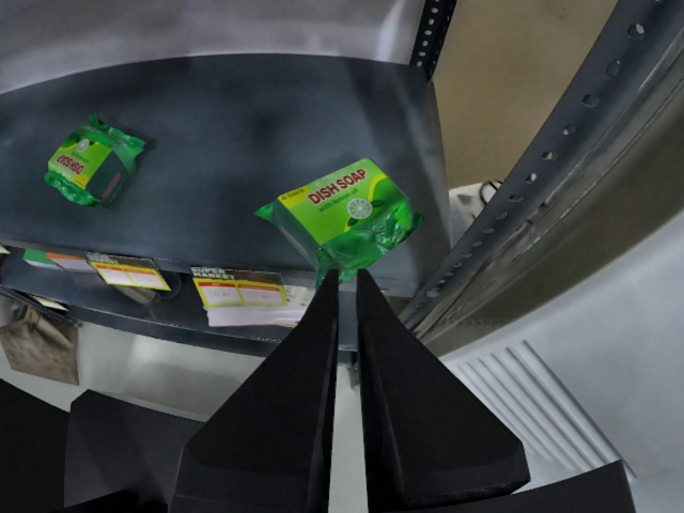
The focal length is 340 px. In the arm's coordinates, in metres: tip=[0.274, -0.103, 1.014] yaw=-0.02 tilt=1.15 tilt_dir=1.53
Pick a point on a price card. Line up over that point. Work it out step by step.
Price card: pixel (270, 293)
Spot straight below the gripper: (322, 390)
Offset right in the picture ≈ -0.065 m
Offset up in the picture ≈ 0.077 m
Picture right, in the arm's axes = (cos(yaw), sin(yaw)) = (cos(-0.02), sin(-0.02)) = (1.000, -0.020)
Picture up, in the arm's axes = (-sin(yaw), cos(yaw)) = (0.020, 1.000)
Move = offset right × picture right + offset up × picture up = -0.065 × (1.000, -0.020) + 0.077 × (0.020, 1.000) = (-0.063, 0.078) m
New position = tip + move = (0.274, -0.103) + (-0.063, 0.078) = (0.211, -0.025) m
Length of the move = √((-0.063)² + 0.078²) = 0.100 m
Already lined up (within 0.02 m)? 0.100 ≥ 0.02, so no
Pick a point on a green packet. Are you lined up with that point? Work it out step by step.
Green packet: pixel (375, 218)
Spot straight below the gripper: (322, 390)
Offset right in the picture ≈ 0.036 m
Offset up in the picture ≈ 0.112 m
Picture right, in the arm's axes = (cos(yaw), sin(yaw)) = (cos(-0.02), sin(-0.02)) = (1.000, -0.020)
Picture up, in the arm's axes = (-sin(yaw), cos(yaw)) = (0.020, 1.000)
Move = offset right × picture right + offset up × picture up = 0.036 × (1.000, -0.020) + 0.112 × (0.020, 1.000) = (0.038, 0.111) m
New position = tip + move = (0.274, -0.103) + (0.038, 0.111) = (0.312, 0.008) m
Length of the move = √(0.038² + 0.111²) = 0.117 m
Lined up (within 0.02 m)? 0.117 ≥ 0.02, so no
